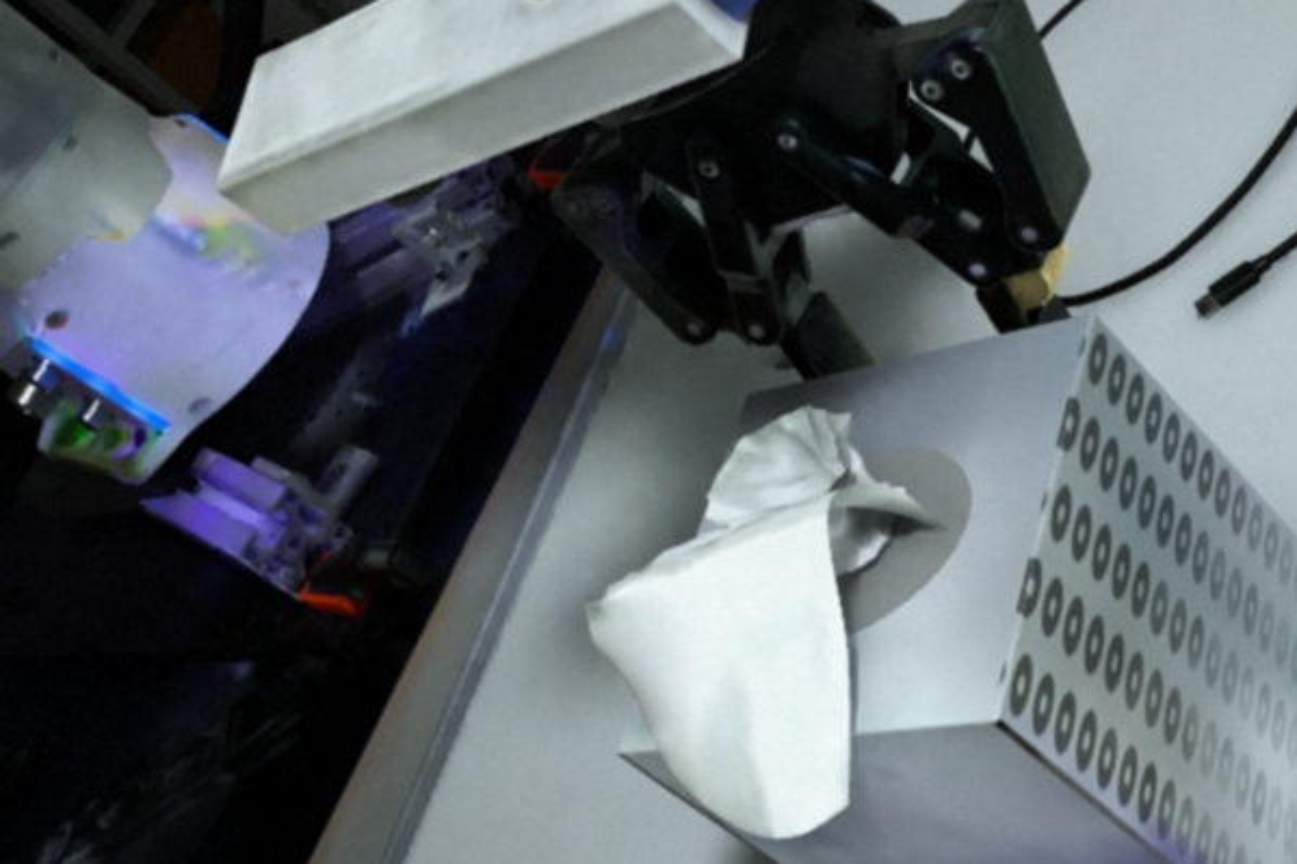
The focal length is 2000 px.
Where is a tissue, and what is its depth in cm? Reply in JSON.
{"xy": [776, 722], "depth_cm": 43.3}
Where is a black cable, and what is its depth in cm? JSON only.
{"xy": [1235, 278], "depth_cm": 63.9}
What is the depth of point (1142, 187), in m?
0.706
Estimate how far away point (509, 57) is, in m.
0.378
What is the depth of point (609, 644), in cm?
44.0
